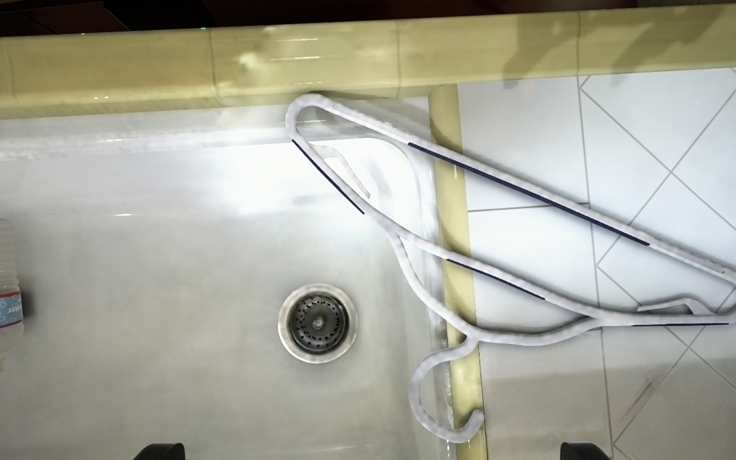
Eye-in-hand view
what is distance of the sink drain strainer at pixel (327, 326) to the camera 17.6 inches.
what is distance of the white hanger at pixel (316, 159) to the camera 9.7 inches.
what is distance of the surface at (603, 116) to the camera 10.3 inches.
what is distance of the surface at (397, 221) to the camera 15.4 inches.
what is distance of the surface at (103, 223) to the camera 16.2 inches.
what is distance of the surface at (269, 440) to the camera 16.4 inches.
